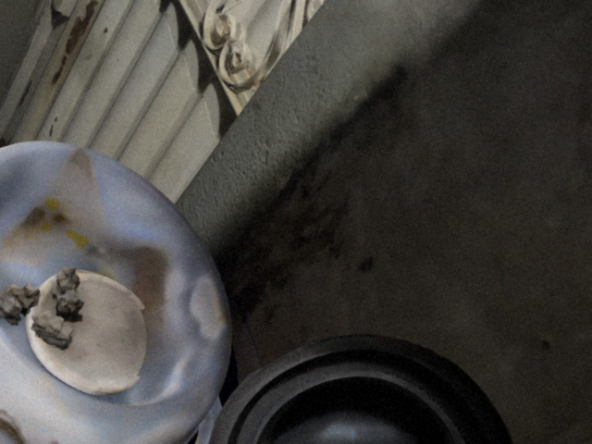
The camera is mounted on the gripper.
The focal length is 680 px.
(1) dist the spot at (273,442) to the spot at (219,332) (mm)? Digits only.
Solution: 191
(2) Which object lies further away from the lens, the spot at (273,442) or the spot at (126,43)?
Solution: spot at (126,43)
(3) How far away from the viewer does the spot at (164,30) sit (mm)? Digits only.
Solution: 1001
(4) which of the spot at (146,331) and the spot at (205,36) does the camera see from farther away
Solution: spot at (205,36)
